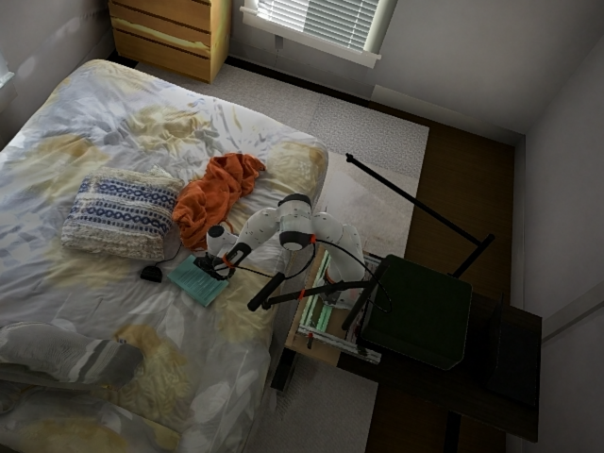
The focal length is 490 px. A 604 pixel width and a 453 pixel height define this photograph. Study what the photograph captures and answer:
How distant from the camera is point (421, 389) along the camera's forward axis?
7.027 ft

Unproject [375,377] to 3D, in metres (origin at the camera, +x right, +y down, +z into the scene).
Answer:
(0.319, 0.657, 2.137)

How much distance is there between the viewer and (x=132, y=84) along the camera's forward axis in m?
2.879

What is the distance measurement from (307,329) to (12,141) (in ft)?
6.000

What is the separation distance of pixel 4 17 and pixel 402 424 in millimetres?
3226

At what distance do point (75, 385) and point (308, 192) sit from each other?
4.940 feet

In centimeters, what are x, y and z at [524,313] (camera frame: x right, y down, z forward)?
(111.0, 43.6, 244.5)

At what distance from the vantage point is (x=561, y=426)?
2.366 meters

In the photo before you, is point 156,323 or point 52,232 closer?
point 156,323

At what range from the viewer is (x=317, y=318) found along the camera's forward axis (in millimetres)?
2241

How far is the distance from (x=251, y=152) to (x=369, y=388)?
1.510 metres

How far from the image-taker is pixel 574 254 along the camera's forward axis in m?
2.738

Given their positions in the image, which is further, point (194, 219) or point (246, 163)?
point (246, 163)

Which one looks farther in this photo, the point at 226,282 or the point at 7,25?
the point at 7,25

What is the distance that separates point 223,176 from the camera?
2.537m

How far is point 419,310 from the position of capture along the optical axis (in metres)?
2.158

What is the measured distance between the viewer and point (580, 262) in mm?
2647
